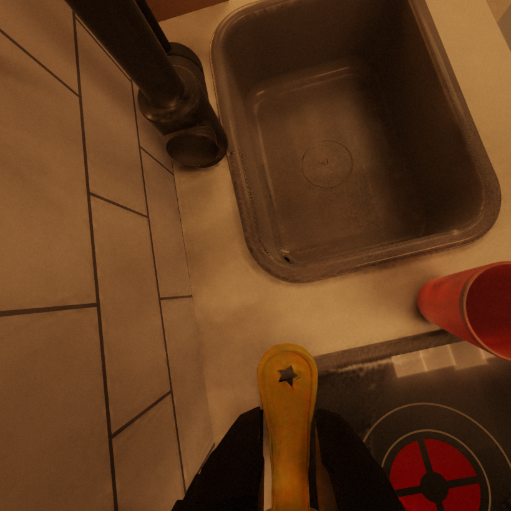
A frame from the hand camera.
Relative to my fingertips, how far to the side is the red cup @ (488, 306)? 0.116 meters to the right
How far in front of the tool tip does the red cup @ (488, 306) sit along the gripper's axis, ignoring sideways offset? 0.019 meters
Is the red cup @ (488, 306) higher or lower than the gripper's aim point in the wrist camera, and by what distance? 0.057 meters up
